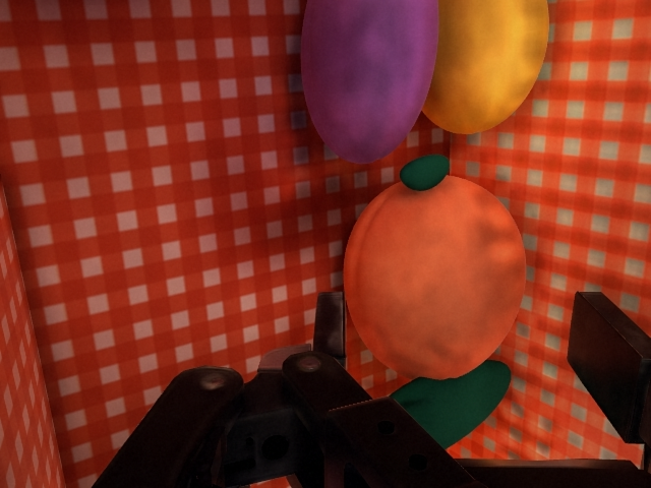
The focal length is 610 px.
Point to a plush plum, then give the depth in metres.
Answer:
[385,80], 0.139 metres

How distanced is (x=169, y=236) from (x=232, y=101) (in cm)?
4.2

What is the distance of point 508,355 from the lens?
215mm

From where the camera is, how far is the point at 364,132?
149 mm

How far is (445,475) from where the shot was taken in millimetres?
83

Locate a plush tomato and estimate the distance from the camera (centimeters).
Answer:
[444, 291], 16.6 centimeters

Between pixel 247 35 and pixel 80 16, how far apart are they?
0.143 ft

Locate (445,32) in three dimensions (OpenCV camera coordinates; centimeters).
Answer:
(3.2, -5.8, 16.5)

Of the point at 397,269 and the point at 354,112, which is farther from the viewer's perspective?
the point at 397,269

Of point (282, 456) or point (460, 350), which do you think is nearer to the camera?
point (282, 456)

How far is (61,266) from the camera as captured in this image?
0.521 feet

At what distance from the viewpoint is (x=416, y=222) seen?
6.58 inches

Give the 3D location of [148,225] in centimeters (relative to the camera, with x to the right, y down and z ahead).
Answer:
(-4.9, -0.5, 16.8)

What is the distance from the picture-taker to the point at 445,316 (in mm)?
169

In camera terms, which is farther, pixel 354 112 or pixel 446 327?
pixel 446 327

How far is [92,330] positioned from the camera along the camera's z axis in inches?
6.57

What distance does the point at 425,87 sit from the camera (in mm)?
146

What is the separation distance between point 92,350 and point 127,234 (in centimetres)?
3.4

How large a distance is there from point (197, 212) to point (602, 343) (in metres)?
0.111
